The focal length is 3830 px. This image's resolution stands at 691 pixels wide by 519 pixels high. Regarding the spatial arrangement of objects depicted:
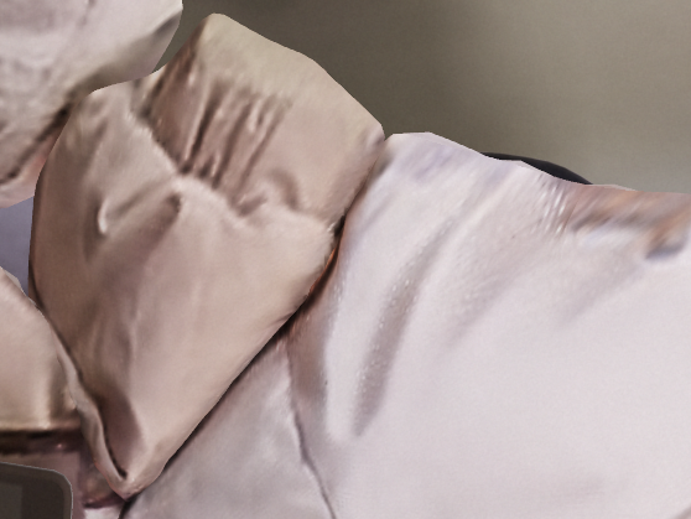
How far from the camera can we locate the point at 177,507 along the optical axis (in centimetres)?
128.9

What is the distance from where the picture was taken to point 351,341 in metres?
1.28

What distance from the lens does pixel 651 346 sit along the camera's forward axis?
1.28m

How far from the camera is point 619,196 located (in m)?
1.32

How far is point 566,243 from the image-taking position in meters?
1.30

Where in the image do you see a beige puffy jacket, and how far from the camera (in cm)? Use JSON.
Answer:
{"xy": [217, 234], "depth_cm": 128.4}

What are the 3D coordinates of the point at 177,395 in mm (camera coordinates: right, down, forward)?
(-56, 46, 1290)

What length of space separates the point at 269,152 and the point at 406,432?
10.9 centimetres

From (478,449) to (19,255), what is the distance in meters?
0.30

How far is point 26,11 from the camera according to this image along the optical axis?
1337mm

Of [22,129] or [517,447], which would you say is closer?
[517,447]

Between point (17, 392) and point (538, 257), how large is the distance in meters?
0.18

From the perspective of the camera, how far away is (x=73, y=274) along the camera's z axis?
1.31m

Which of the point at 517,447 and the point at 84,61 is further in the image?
the point at 84,61

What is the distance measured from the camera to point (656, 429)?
1.28 m

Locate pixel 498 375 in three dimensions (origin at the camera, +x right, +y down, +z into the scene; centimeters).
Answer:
(5.1, 3.9, 127.0)

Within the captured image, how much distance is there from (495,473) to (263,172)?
13.1 cm
